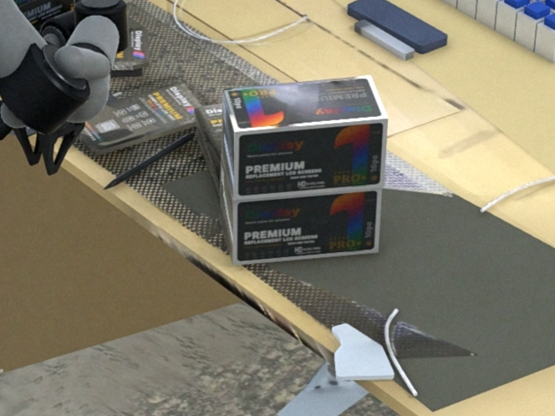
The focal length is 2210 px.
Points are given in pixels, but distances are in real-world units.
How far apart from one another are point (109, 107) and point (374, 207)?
0.476 metres

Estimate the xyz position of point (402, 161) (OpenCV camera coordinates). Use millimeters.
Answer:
(168, -63, 2984)

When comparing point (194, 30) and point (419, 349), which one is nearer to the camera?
point (419, 349)

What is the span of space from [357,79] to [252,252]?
9.95 inches

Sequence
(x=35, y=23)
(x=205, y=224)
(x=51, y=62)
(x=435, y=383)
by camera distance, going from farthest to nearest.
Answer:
(x=35, y=23)
(x=205, y=224)
(x=435, y=383)
(x=51, y=62)

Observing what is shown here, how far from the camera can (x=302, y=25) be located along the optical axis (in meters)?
3.271

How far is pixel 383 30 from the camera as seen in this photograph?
3253mm

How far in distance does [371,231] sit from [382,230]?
6.5cm

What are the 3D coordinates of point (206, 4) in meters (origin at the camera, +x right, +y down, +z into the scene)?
(-0.107, -0.305, 3.315)

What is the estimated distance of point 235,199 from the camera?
8.913 ft

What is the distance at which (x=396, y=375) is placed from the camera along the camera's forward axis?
2.617 metres

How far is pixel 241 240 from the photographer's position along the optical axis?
108.74 inches

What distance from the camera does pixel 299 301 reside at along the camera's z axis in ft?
8.955

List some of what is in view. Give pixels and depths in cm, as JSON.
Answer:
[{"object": "carton", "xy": [316, 139], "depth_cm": 269.0}, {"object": "dark grey mat", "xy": [531, 308], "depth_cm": 272.6}, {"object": "black pen", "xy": [145, 162], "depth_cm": 295.2}]

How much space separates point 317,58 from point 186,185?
0.371 meters

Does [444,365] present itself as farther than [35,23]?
No

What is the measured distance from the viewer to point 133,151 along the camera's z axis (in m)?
2.990

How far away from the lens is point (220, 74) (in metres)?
3.154
